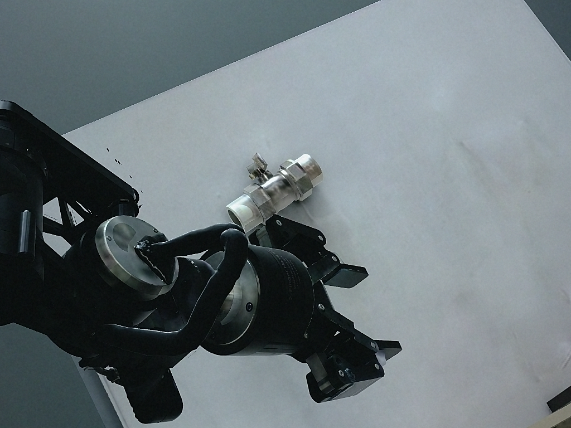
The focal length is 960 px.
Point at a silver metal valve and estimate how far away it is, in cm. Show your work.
Pixel: (275, 197)
Endpoints: (226, 210), (310, 156)
Size in the image = sqrt((310 - 226)**2 + (210 - 156)**2) = 100 px
True size ~ 9.9 cm
Depth = focal length * true size / size in the image = 960 * 9.9 / 100 = 95.0 cm
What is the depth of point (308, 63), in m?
1.029
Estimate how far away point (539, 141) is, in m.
1.012
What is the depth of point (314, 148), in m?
0.987
